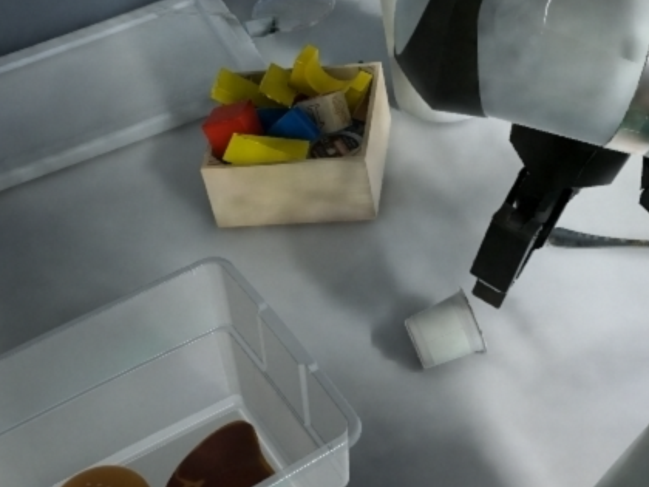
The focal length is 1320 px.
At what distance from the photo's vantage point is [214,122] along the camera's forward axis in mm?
1041

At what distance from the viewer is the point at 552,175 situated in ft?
2.56

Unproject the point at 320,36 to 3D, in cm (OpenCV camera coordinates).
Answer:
(-0.4, -19.9, 127.1)

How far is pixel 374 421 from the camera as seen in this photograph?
0.90 meters

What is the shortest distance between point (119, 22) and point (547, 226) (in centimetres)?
64.1

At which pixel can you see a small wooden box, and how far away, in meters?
(351, 194), 1.037 meters

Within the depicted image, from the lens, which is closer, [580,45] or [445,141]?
[580,45]

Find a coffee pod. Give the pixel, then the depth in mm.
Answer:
(444,319), 900 mm

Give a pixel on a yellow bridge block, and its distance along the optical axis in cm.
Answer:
[311, 76], 109.2 cm

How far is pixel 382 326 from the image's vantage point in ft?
3.16

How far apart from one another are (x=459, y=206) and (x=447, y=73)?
0.45 m

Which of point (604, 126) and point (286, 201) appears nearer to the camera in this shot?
point (604, 126)

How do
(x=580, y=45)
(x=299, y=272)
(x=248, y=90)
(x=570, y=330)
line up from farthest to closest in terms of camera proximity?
(x=248, y=90), (x=299, y=272), (x=570, y=330), (x=580, y=45)

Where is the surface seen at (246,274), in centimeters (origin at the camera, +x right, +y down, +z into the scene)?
(-6.0, 2.4, 103.1)

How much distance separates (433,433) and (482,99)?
0.33 m

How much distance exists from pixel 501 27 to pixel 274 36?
2.368 ft

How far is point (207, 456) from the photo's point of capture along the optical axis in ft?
2.87

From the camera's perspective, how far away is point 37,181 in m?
1.17

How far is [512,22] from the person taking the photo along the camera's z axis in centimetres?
58.2

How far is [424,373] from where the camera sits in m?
0.92
